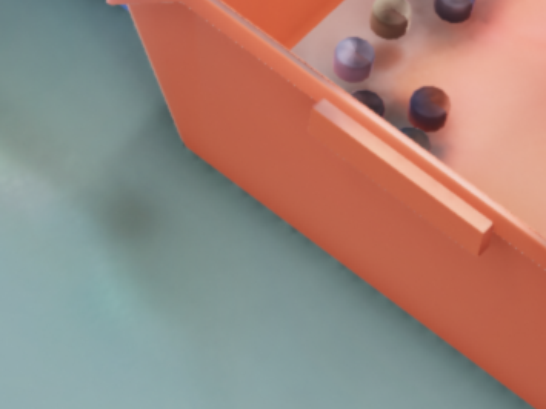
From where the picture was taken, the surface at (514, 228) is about 72.7 cm away.
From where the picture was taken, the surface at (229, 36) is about 75.3 cm away.
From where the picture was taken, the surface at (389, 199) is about 76.2 cm away.
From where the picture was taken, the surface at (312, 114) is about 74.3 cm away.
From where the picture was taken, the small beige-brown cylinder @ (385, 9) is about 82.5 cm away.
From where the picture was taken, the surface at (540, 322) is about 75.3 cm away.
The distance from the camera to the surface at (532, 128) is 81.9 cm.
